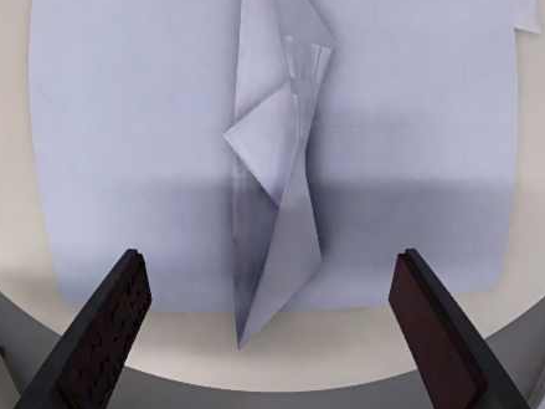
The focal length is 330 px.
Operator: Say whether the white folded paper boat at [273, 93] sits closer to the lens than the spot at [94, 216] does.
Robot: Yes
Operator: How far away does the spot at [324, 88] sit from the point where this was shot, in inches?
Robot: 6.1 in
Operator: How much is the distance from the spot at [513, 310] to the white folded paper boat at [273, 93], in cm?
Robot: 22.3 cm
